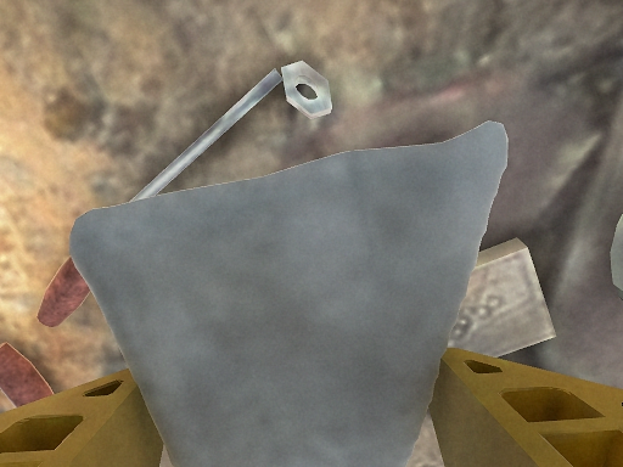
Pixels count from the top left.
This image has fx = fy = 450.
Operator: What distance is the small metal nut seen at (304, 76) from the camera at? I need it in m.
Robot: 0.177 m.
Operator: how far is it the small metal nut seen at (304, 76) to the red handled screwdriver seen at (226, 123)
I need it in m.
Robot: 0.039 m.
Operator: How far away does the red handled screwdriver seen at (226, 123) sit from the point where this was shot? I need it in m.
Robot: 0.189 m.
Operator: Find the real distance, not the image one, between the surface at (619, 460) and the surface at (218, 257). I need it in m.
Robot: 0.065 m.
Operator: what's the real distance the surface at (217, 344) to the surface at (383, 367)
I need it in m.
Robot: 0.031 m.
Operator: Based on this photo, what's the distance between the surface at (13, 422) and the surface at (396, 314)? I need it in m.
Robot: 0.065 m.
